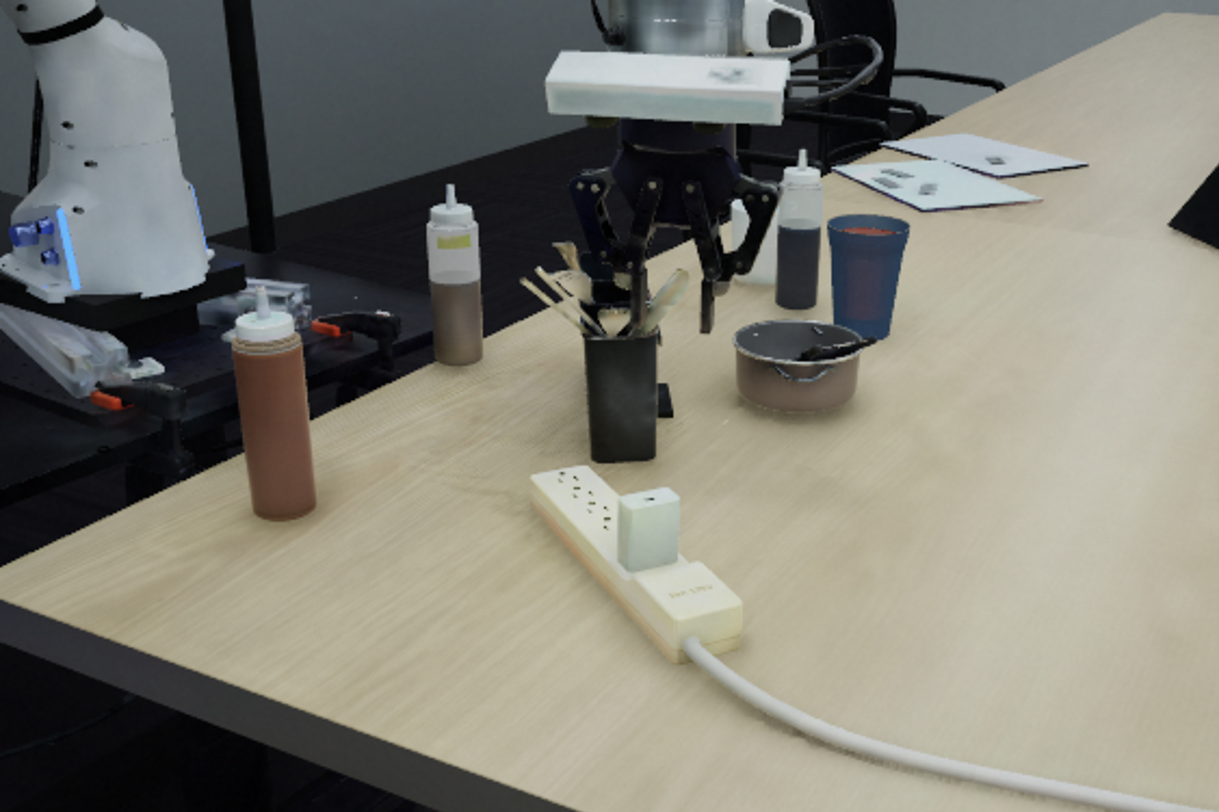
Input: From this photo, how wide is the sauce bottle seen at (273, 395) in inches? Number only.
Output: 1.8
Input: Estimate the camera's range to the half full sauce bottle seen at (451, 349). In inches, please. Number only.
Output: 52.0
Input: What's the depth to the white power strip seen at (698, 605) in inches? Number only.
Output: 33.2
Input: Please tell me the depth of the black utensil holder seen at (609, 390) as seen from the camera. In inches, please. Number only.
Output: 43.2
Input: For this image, determine the depth of the sauce bottle seen at (273, 395). In inches, please. Number only.
Output: 38.3
